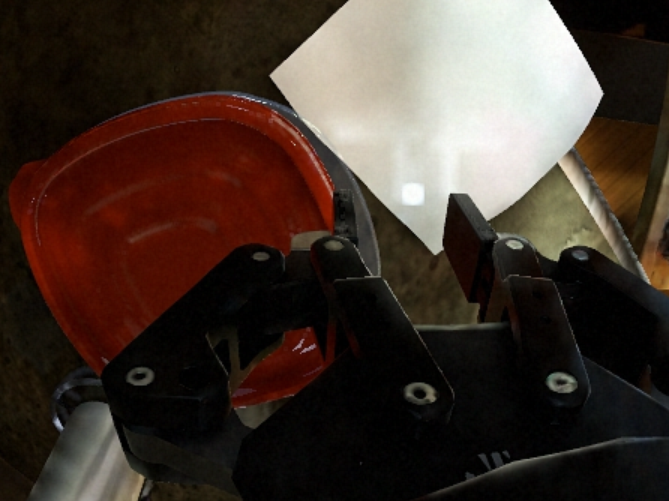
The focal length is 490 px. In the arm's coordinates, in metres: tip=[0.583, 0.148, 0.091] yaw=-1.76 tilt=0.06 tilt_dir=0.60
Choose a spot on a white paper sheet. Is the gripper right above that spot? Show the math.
White paper sheet: at (453, 117)
Spot straight below the gripper: (374, 136)
Offset right in the picture: about 0.046 m
Offset up in the picture: about 0.013 m
Picture right, in the arm's axes = (cos(yaw), sin(yaw)) = (cos(-1.76), sin(-1.76)) = (-0.188, -0.982)
Picture up, in the arm's axes = (-sin(yaw), cos(yaw)) = (0.982, -0.188)
Move = offset right * picture right + offset up * picture up = 0.046 * (-0.188, -0.982) + 0.013 * (0.982, -0.188) = (0.004, -0.048) m
Goal = tip + move = (0.583, 0.148) + (0.004, -0.048) = (0.587, 0.100) m
Length of the move = sqrt(0.004^2 + (-0.048)^2) = 0.048 m
Lined up (within 0.02 m)? 0.048 >= 0.02, so no
